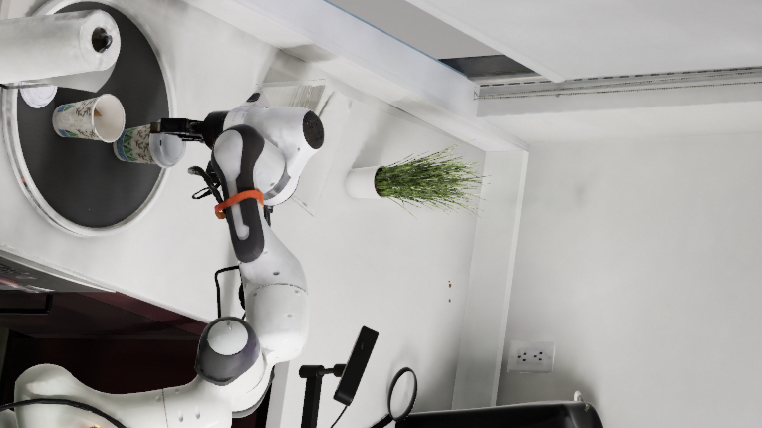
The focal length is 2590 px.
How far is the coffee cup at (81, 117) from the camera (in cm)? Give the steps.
Real span ~ 13.5 cm
Endpoints: (52, 117), (125, 117)
Span in the image = 125 - 52 = 73 px
Depth = focal length * real span / span in the image = 2590 * 13.5 / 73 = 479.0 cm
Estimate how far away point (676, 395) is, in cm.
539.9
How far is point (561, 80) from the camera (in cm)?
548.5
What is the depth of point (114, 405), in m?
4.27
